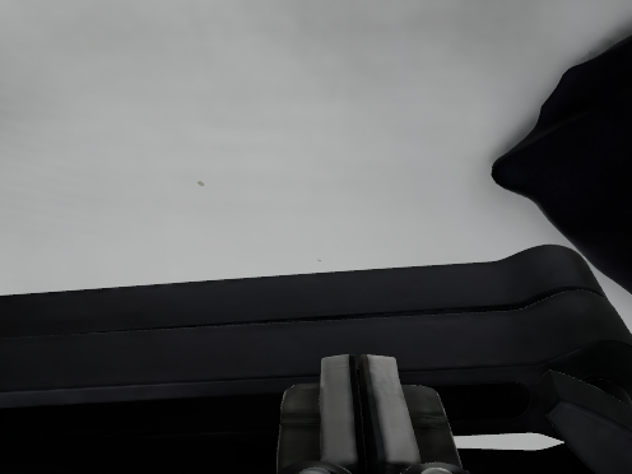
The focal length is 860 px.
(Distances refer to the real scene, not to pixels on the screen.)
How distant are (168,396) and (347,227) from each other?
0.751 feet

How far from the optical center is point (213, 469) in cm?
17.8

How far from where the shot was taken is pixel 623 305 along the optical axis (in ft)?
1.379

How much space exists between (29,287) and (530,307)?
29.1 cm

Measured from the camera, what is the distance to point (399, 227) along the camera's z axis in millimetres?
406

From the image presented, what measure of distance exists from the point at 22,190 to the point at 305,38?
15.0cm

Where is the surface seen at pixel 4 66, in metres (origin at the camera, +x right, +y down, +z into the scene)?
(-0.136, -0.074, 0.377)

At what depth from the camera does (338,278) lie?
225 mm

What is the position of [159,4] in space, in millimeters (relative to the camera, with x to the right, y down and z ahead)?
(-66, -98, 365)

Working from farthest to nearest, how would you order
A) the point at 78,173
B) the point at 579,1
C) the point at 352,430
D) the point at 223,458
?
the point at 78,173 > the point at 579,1 > the point at 223,458 > the point at 352,430

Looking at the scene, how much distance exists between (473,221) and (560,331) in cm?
21.8

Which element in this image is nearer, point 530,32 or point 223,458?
point 223,458

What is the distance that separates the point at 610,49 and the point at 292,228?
0.159m

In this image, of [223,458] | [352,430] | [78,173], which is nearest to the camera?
[352,430]

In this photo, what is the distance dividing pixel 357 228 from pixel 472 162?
0.200 ft

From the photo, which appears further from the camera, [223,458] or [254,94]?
[254,94]

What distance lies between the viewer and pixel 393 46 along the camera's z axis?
14.61 inches

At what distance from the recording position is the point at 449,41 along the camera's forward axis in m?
0.370

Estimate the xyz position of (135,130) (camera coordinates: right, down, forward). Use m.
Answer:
(-0.081, -0.048, 0.388)

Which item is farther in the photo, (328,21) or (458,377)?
(328,21)

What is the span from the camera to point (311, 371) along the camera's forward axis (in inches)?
7.26

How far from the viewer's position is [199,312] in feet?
0.702

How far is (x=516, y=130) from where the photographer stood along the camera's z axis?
385mm
